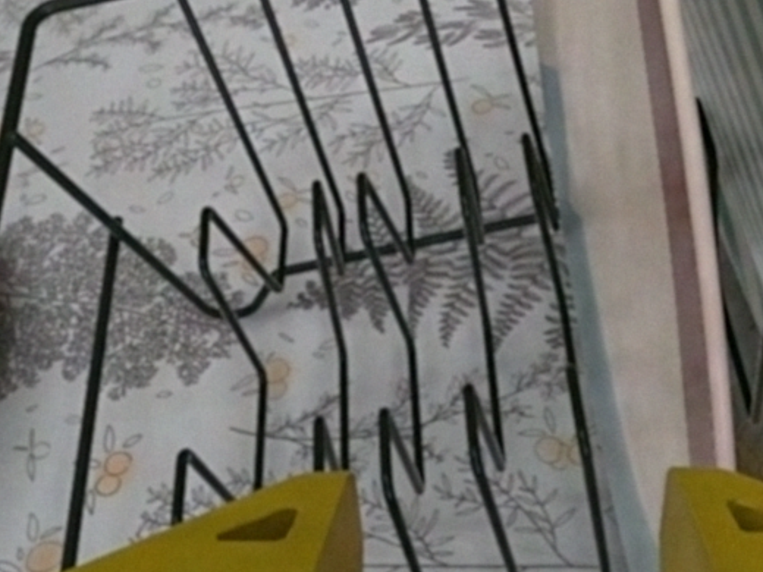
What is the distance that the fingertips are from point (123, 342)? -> 13.7 inches
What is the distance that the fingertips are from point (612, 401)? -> 9.6 inches
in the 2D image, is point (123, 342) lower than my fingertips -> no
